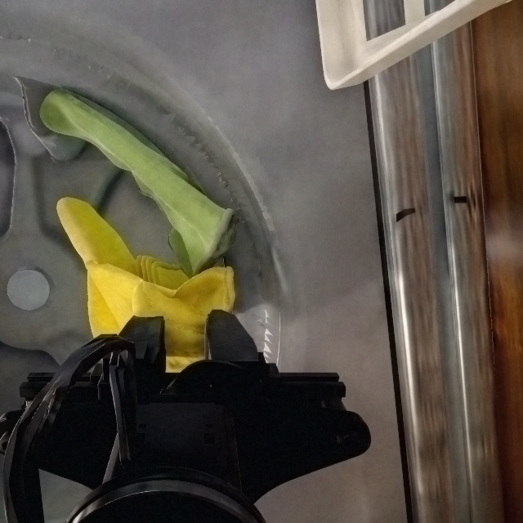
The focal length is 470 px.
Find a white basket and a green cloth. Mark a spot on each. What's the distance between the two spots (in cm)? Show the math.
White basket: at (368, 57), depth ≈ 15.4 cm
Green cloth: at (183, 207), depth ≈ 17.3 cm
Difference across the image ≈ 7.8 cm
Depth difference = 17.3 − 15.4 = 1.9 cm
Total distance = √(difference across the image² + depth difference²) = √(7.8² + 1.9²) = 8.0 cm
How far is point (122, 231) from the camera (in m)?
0.306
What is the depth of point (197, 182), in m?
0.215
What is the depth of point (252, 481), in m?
0.128
